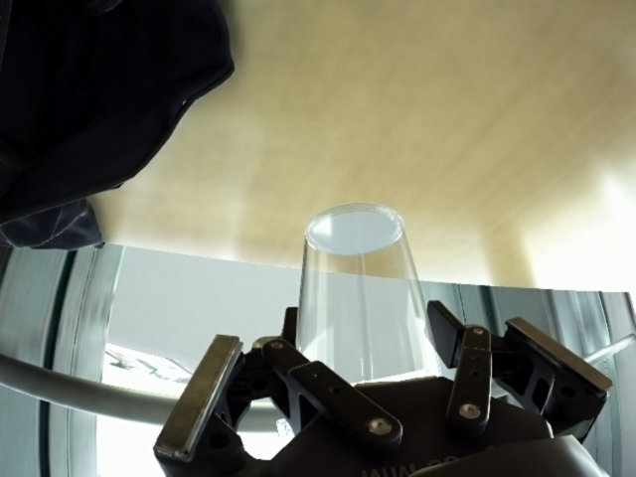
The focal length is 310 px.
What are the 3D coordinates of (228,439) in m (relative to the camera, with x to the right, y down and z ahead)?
(-0.024, 0.053, 0.066)

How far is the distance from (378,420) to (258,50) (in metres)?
0.15

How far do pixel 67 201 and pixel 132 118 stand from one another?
1.77 inches

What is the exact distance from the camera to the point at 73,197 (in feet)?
0.28

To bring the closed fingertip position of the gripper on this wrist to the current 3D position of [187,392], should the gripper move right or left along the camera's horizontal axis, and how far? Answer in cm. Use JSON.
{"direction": "left", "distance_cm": 6.3}

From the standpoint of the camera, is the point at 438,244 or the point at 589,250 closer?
the point at 438,244

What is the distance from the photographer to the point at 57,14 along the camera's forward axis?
0.243ft

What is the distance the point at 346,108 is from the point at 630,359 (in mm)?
1670

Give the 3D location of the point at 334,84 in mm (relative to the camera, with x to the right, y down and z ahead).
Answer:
(8, -76, 139)

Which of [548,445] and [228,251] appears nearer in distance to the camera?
[548,445]

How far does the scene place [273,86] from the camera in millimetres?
138

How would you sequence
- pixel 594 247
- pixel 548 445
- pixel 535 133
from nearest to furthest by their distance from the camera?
1. pixel 548 445
2. pixel 535 133
3. pixel 594 247

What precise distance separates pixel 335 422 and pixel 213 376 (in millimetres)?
40

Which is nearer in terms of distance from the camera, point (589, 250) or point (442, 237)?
point (442, 237)

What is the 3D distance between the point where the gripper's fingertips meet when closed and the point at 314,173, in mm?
95

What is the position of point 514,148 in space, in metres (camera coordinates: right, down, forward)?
(0.135, -0.062, 0.173)

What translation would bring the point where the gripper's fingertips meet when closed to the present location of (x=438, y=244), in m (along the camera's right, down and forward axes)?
(0.098, -0.036, 0.127)

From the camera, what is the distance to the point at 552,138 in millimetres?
161

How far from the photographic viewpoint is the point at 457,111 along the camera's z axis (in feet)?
0.49

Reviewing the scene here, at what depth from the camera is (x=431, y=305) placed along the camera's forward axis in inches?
6.04

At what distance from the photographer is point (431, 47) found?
117 mm

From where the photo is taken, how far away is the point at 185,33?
102mm

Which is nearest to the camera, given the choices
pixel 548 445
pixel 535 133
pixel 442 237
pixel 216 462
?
pixel 548 445

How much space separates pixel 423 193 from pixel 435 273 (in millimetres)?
179

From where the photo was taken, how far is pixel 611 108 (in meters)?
0.13

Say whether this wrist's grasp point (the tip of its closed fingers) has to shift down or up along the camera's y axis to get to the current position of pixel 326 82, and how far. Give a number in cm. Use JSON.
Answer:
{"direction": "up", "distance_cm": 12.0}

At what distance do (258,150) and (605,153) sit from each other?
0.27m
